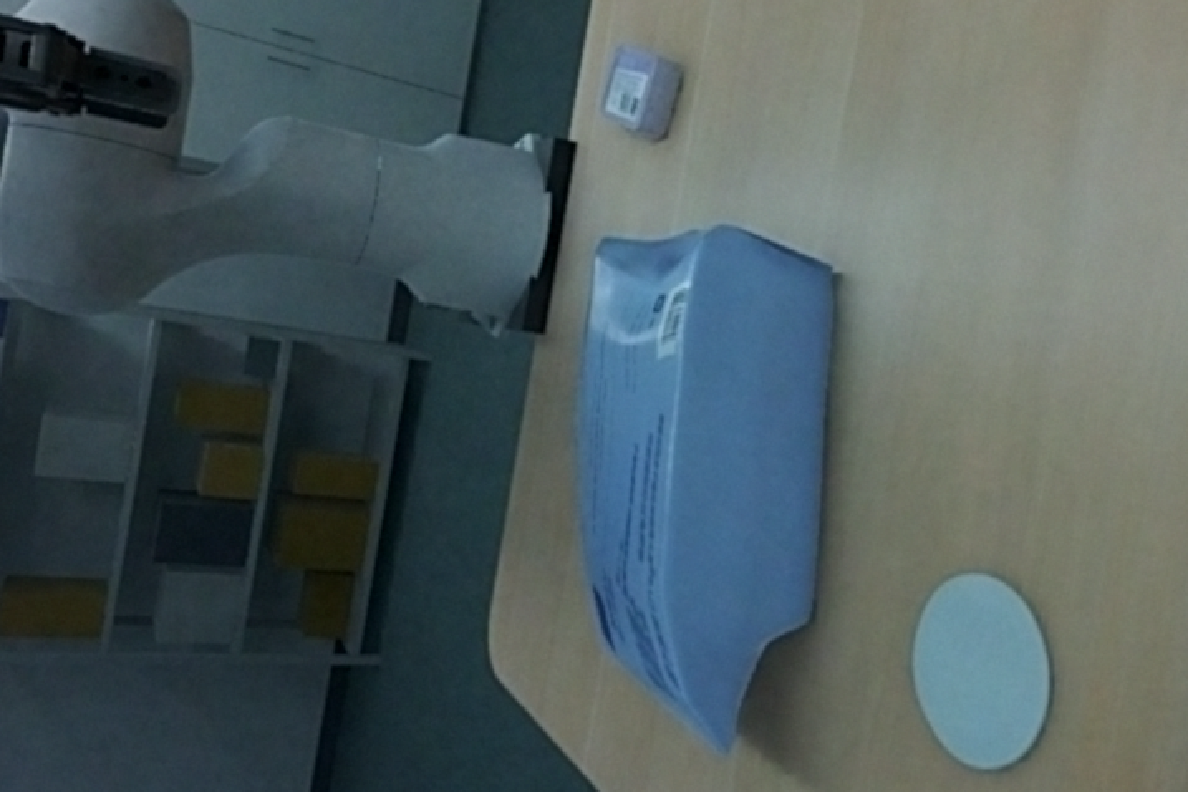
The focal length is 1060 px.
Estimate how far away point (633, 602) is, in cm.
49.9
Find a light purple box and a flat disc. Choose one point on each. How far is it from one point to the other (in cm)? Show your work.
Light purple box: at (642, 88), depth ≈ 76.0 cm
Flat disc: at (985, 625), depth ≈ 43.3 cm
Difference across the image ≈ 35.5 cm
Depth difference = 76.0 − 43.3 = 32.7 cm
Distance = √(difference across the image² + depth difference²) = √(35.5² + 32.7²) = 48.3 cm
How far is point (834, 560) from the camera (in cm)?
53.0
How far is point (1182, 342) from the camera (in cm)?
37.6
